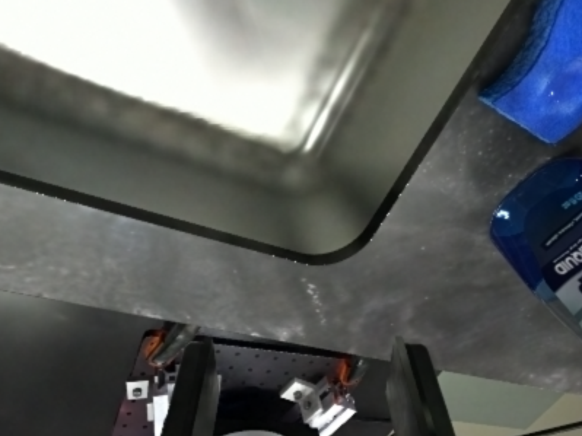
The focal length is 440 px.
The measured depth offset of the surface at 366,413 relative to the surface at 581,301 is 0.411 metres.
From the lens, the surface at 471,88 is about 0.297 metres away.
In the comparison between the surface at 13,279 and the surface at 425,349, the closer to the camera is the surface at 425,349.
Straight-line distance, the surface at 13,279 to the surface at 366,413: 0.562 metres.
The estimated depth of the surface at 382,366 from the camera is 0.637 metres.
